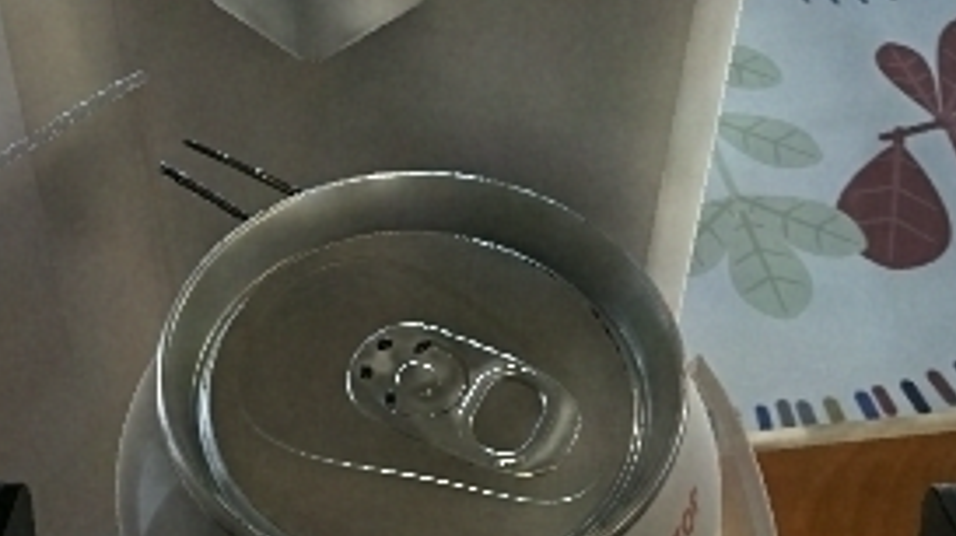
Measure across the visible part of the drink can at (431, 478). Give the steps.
Physical size ~ 6.3 cm
Opposite edges: (115, 478), (721, 478)
Apparent size = 721 - 115 = 606 px
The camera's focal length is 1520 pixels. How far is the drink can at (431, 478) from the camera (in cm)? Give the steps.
Depth = focal length * physical size / apparent size = 1520 * 6.3 / 606 = 15.8 cm
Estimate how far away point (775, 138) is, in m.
1.948
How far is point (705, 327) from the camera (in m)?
1.715
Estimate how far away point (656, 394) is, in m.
0.158
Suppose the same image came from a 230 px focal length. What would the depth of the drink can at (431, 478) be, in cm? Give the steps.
Depth = focal length * physical size / apparent size = 230 * 6.3 / 606 = 2.4 cm
